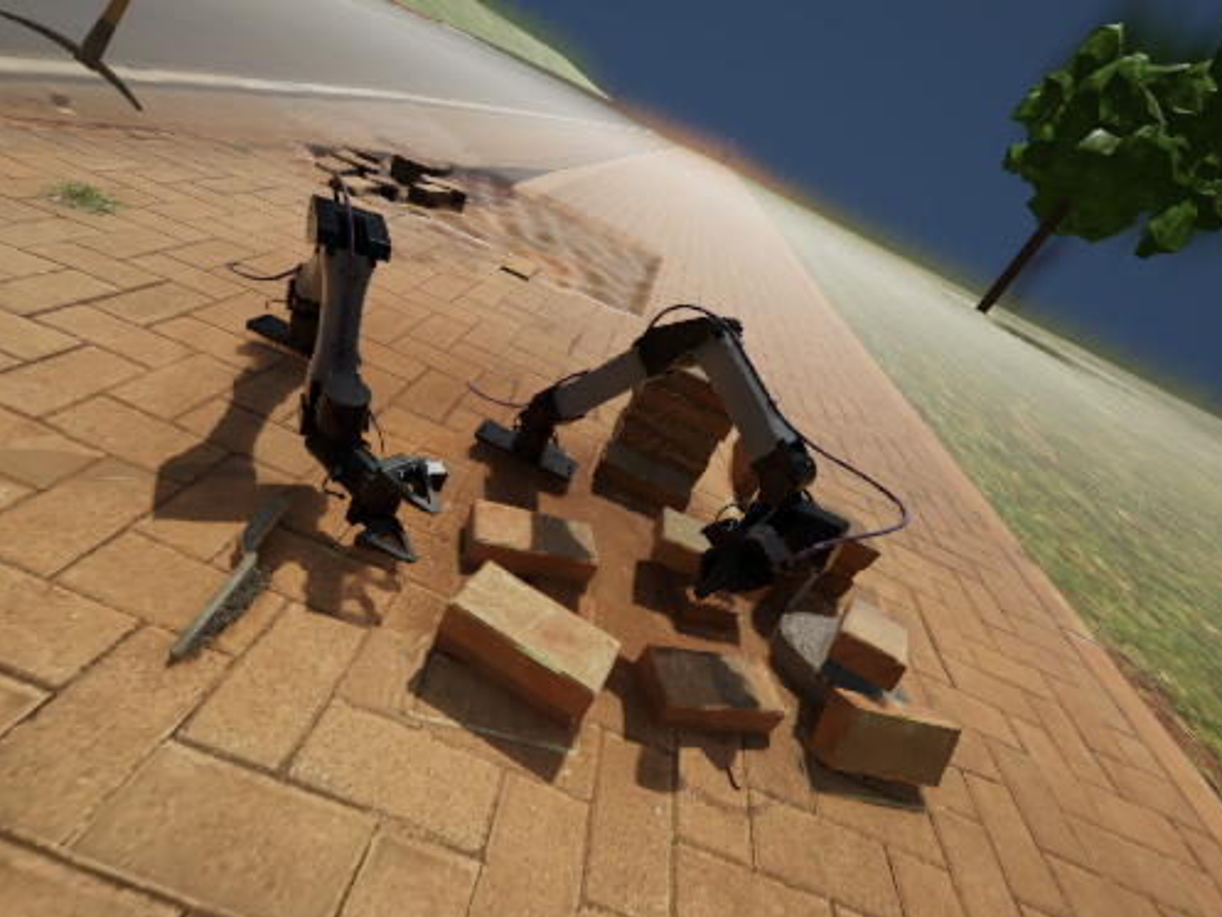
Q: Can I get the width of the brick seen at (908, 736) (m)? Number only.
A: 0.106
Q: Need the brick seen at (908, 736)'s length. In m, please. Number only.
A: 0.205
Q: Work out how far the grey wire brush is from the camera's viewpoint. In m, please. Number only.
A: 0.685
